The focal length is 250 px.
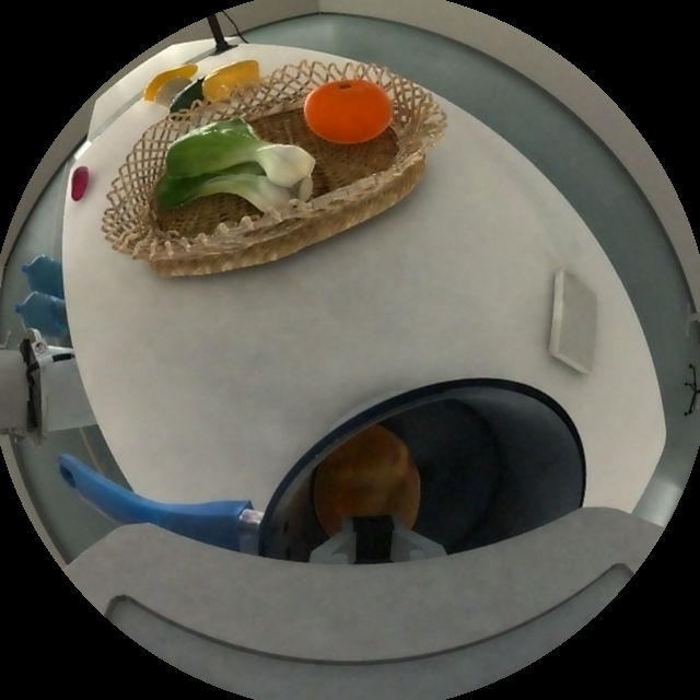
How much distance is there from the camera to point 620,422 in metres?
0.16

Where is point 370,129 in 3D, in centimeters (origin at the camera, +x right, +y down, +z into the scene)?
(1.7, -18.2, 14.9)

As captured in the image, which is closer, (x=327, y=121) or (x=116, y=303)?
(x=327, y=121)

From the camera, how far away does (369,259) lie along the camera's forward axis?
0.18 meters

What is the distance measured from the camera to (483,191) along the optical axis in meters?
0.19

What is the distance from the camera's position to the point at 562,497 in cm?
8.9

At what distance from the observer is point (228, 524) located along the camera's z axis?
0.09 m

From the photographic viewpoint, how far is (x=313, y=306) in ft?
0.58

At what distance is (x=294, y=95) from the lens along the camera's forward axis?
0.570 feet

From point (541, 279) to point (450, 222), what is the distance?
0.337 feet

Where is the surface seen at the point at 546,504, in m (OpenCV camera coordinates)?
(0.124, 0.098, 0.101)

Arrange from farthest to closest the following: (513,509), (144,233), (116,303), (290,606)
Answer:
(116,303)
(144,233)
(513,509)
(290,606)

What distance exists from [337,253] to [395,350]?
0.279 ft

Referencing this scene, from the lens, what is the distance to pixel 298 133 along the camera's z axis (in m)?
0.18

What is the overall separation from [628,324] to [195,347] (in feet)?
1.58

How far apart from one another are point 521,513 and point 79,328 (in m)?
0.48
